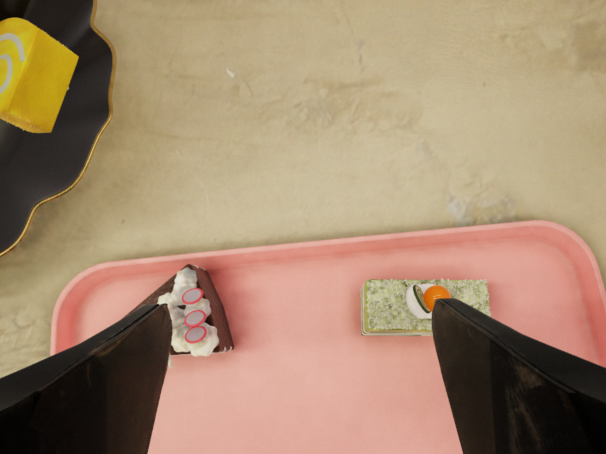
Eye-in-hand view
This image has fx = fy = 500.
The range from the camera to the yellow dessert located at (x=16, y=55) is 28cm.
The range from the camera to pixel (x=314, y=195) is 31cm.
The range from the camera to pixel (x=97, y=396) is 10cm.
The range from the camera to pixel (x=512, y=139) is 32cm.
The range from the camera to pixel (x=160, y=362) is 14cm.
The range from the camera to pixel (x=1, y=294) is 29cm.
In camera coordinates, pixel (x=198, y=85) has a depth of 33cm.
